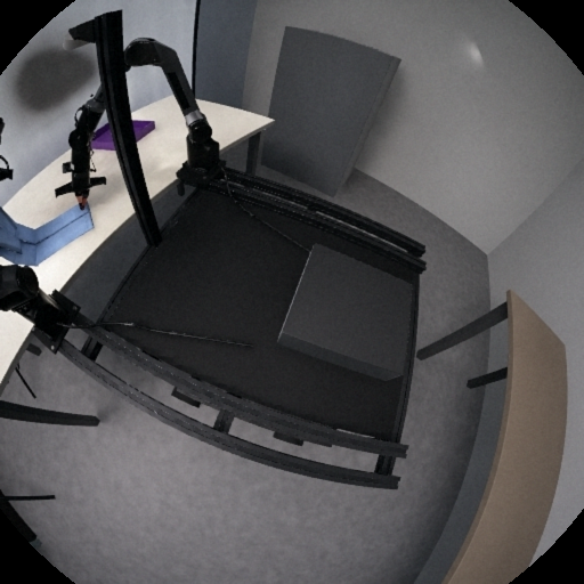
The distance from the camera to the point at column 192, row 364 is 45 cm.
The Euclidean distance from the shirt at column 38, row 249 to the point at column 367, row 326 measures 90 cm.
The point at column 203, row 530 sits 73 cm from the camera.
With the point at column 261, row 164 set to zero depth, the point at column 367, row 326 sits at -147 cm.
